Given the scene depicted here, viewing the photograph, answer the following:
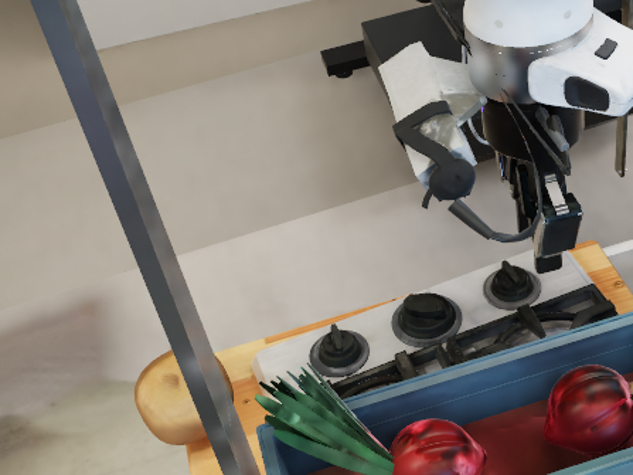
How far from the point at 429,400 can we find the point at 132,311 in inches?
48.47

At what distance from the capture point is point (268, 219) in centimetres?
188.8

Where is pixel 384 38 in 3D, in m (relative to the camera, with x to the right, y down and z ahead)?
(0.138, -0.400, 2.000)

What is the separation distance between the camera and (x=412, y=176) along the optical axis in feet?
6.26

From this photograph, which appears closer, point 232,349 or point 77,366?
point 232,349

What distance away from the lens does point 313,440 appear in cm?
57.0

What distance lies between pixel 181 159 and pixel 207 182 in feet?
0.34

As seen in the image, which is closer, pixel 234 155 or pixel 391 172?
pixel 391 172

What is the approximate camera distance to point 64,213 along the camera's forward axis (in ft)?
6.58

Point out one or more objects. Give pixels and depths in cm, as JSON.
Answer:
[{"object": "red toy vegetable", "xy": [574, 413], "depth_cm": 55.8}]

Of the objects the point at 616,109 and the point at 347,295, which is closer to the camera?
the point at 616,109

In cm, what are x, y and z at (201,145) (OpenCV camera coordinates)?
(-23.8, -19.2, 209.8)

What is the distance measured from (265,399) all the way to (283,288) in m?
1.19

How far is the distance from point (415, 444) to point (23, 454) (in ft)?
3.80

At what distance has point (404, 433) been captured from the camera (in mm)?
570

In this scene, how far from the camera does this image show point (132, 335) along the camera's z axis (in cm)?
172.4

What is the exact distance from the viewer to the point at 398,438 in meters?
0.57

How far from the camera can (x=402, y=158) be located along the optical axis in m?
1.95
